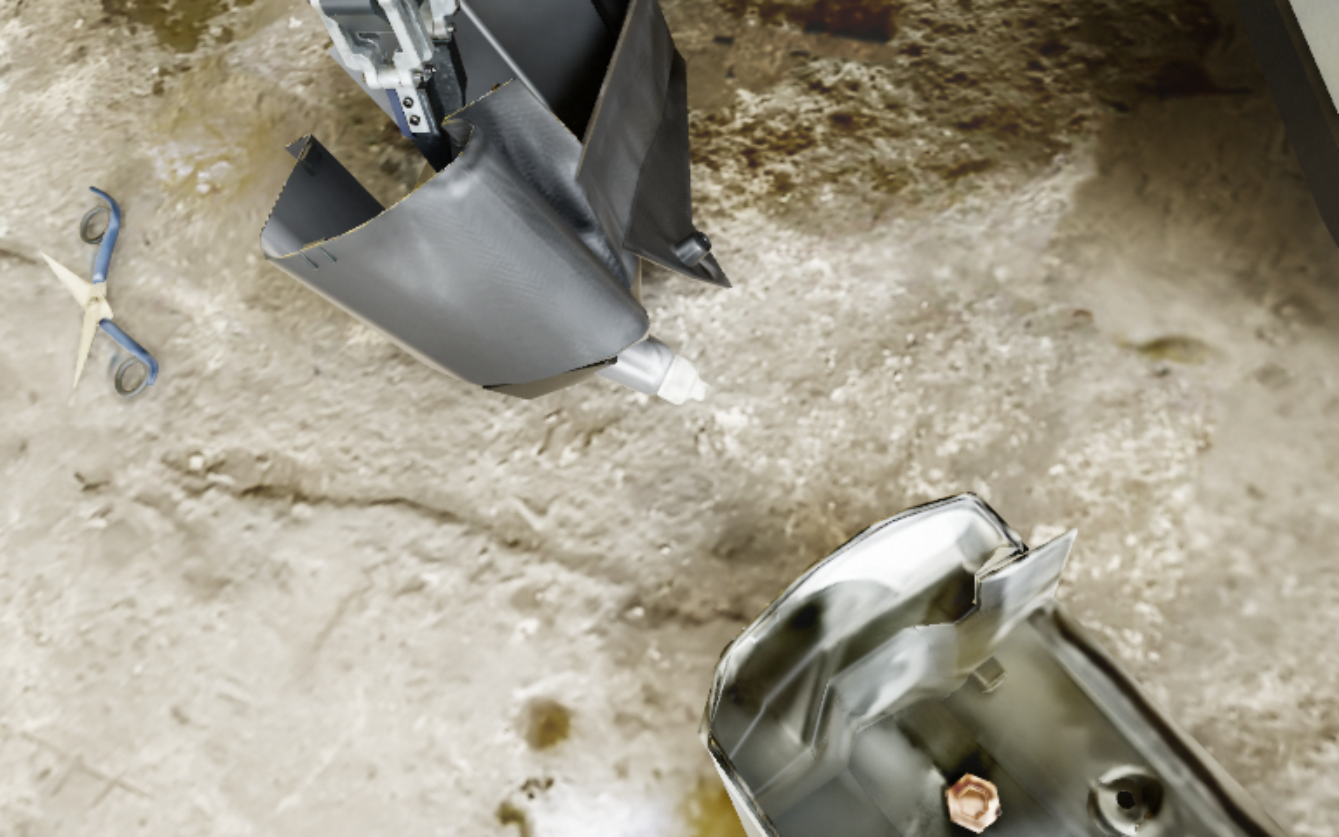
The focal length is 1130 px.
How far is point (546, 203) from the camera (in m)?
0.535
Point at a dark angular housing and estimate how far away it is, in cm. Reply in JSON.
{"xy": [562, 143], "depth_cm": 53.3}
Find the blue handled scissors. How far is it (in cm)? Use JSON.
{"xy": [91, 319], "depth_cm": 78.1}
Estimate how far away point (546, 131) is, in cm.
52.7
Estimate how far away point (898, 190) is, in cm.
70.5
